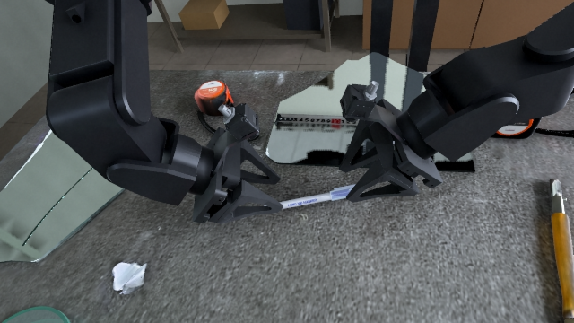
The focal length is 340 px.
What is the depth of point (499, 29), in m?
1.657
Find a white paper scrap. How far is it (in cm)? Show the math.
Location: (130, 276)
Endpoints: (129, 263), (130, 293)
Apparent span = sqrt((130 - 129)**2 + (293 - 263)**2) = 30 px
Real span ~ 4.0 cm
Depth = focal length * real span / apparent span = 340 * 4.0 / 30 = 45.3 cm
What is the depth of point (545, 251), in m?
0.382
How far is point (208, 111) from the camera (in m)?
0.611
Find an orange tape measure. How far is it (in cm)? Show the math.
Location: (216, 90)
Endpoints: (199, 120), (225, 84)
Apparent span = sqrt((225 - 199)**2 + (120 - 84)**2) = 44 px
Real span ~ 8.0 cm
Depth = focal length * real span / apparent span = 340 * 8.0 / 44 = 61.8 cm
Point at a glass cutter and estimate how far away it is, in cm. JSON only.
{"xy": [563, 254], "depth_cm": 36.5}
